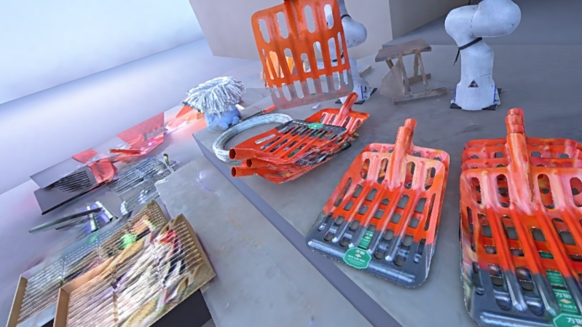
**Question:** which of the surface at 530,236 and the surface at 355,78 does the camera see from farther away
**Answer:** The surface at 355,78.

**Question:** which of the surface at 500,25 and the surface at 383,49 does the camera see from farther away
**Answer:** The surface at 383,49.

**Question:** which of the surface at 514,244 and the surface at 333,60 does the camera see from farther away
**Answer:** The surface at 333,60.

